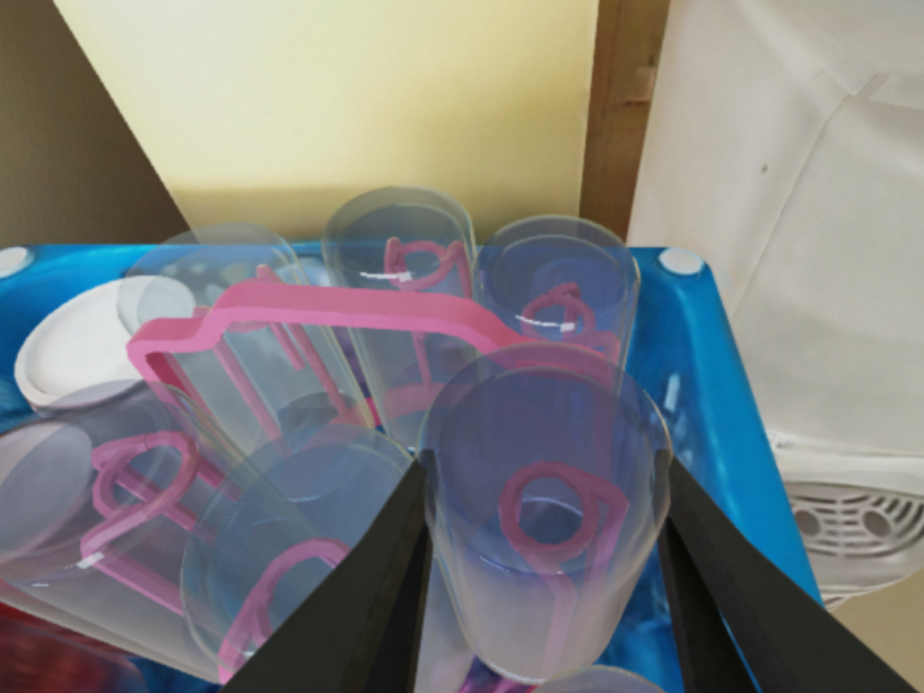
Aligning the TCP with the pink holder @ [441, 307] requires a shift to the left.
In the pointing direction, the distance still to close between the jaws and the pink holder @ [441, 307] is thirty-three millimetres.
